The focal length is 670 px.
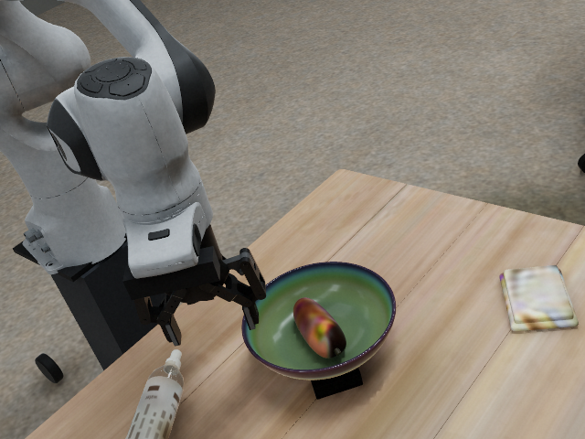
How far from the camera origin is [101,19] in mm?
753

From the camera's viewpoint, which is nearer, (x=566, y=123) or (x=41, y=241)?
(x=41, y=241)

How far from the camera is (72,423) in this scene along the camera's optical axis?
0.887 m

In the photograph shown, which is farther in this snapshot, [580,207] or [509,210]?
[580,207]

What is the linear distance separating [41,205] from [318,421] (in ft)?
2.046

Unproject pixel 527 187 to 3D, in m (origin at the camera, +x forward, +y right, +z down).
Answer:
(1.850, 0.653, -0.090)

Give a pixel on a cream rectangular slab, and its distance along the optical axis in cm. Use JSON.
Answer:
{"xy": [547, 294], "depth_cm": 86.2}

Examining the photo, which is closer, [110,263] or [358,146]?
[110,263]

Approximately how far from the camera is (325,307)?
911mm

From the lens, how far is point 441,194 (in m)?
1.127

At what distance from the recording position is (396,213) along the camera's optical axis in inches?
43.75

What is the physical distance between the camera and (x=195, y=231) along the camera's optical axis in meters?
0.650

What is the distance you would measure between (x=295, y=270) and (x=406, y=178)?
116.5 centimetres

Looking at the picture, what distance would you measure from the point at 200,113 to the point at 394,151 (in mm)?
1503

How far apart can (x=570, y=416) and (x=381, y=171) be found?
55.00 inches

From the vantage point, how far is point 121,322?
4.095 ft

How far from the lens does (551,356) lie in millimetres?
806

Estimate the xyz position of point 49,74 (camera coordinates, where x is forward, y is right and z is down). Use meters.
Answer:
(1.026, -0.373, -0.223)

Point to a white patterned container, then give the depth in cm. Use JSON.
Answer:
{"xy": [162, 406], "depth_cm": 82.0}
